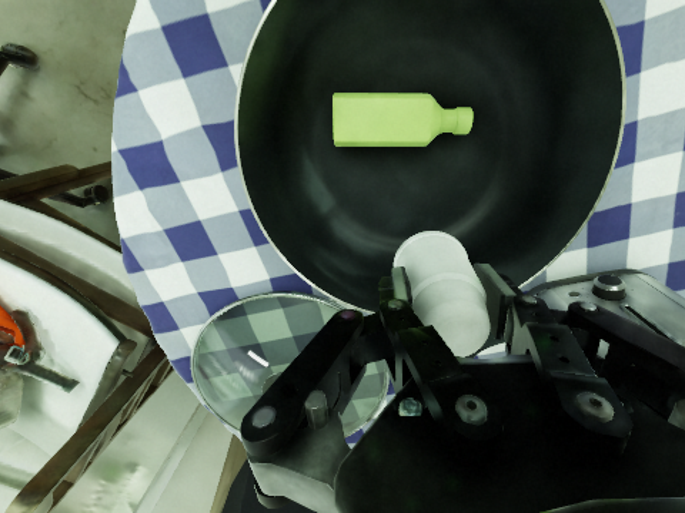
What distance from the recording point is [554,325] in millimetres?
92

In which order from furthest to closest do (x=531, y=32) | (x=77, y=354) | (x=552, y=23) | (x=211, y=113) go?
(x=77, y=354) > (x=211, y=113) > (x=531, y=32) > (x=552, y=23)

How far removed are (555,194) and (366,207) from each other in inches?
6.55

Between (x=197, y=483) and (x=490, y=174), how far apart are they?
1.239m

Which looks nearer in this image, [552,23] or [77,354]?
[552,23]

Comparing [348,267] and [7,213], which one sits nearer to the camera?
[348,267]

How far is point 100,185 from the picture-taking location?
110.1 cm

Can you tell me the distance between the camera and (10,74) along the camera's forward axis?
101.2 centimetres

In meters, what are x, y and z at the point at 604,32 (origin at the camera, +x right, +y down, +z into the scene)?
(0.150, -0.128, 0.167)

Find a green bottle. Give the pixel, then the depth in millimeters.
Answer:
(356,127), 260 millimeters

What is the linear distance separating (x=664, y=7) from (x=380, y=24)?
0.232 metres

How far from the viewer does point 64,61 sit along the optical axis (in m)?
0.984

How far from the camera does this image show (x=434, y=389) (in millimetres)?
71

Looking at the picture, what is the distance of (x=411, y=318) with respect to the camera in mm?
111

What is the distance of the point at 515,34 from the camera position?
0.232 meters

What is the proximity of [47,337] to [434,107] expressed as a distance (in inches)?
31.57

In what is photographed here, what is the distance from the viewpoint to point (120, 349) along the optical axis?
58.4 centimetres

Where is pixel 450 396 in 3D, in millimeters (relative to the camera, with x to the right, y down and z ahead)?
(24, 32, 68)
